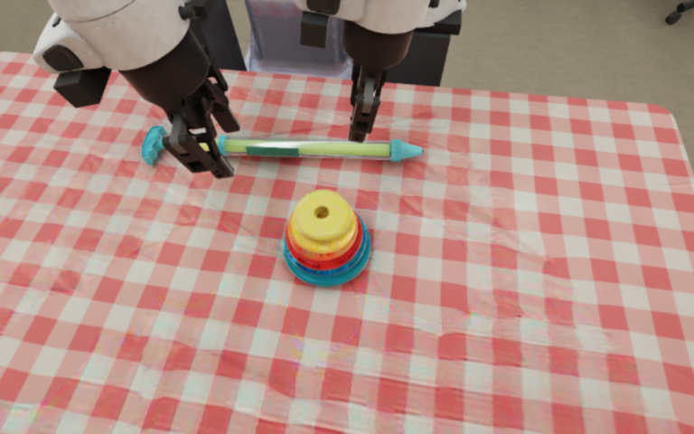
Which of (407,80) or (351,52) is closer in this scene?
(351,52)

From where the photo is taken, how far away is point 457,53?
177.6 cm

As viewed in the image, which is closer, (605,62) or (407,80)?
(407,80)

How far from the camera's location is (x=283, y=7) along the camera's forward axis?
80.9cm

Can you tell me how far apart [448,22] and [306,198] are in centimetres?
49.1

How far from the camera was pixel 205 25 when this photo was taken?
83.4 cm

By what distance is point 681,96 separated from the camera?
1.616 meters

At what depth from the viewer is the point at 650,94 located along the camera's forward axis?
1625 mm

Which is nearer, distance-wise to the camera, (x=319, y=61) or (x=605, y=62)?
(x=319, y=61)

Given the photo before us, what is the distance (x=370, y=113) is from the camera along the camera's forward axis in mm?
448

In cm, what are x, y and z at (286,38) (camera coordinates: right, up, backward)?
(-13.1, 38.9, -87.1)

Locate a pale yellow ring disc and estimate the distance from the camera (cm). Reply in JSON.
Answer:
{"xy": [311, 209], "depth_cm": 47.2}

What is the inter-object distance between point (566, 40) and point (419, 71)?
1.372 metres

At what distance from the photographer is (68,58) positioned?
334 mm

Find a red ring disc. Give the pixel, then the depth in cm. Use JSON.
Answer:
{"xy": [344, 256], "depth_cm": 48.9}

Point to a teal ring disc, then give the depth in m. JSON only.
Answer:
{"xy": [323, 284], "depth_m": 0.505}

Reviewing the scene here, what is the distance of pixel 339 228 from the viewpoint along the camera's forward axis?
18.04 inches

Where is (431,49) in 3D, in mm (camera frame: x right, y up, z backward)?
(165, 328, -781)

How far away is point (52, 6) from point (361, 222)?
0.370 meters

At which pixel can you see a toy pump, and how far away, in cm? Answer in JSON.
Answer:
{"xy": [322, 145], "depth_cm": 59.4}

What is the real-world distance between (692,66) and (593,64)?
41.0cm
